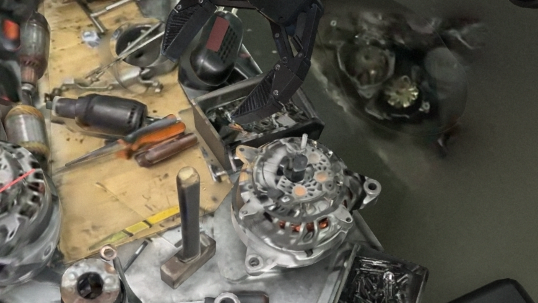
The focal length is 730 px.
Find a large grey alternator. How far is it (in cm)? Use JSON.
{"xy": [285, 189], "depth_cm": 86.6}
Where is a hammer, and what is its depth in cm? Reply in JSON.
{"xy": [173, 271], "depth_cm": 95.1}
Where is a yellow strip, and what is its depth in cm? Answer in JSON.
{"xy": [152, 220], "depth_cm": 101.7}
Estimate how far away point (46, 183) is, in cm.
90.6
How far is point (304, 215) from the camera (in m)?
0.862
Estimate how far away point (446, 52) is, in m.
2.196
